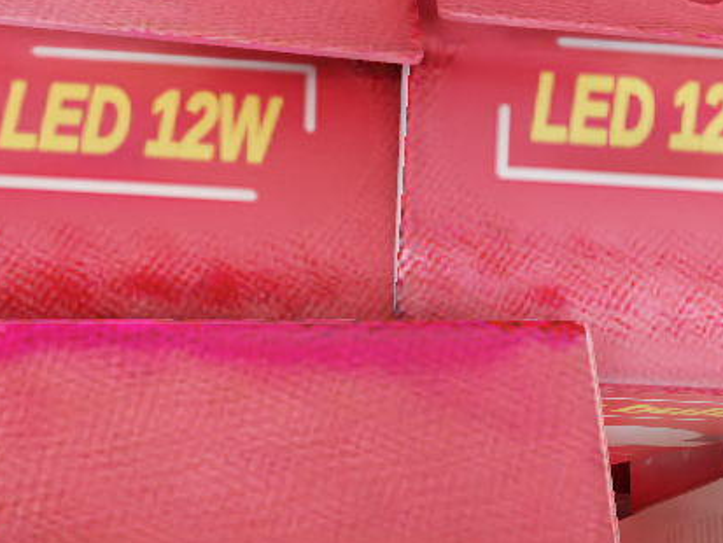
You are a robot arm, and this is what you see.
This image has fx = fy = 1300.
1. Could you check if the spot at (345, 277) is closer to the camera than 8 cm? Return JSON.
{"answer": false}
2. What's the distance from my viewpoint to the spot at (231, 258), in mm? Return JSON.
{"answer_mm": 135}
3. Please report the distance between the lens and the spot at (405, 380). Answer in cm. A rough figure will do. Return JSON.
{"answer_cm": 11}
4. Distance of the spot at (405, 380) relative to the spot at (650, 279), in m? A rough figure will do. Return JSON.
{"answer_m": 0.04}
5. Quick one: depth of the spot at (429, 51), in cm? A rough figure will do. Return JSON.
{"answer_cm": 14}
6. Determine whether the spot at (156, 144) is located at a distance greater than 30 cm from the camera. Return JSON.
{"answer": false}
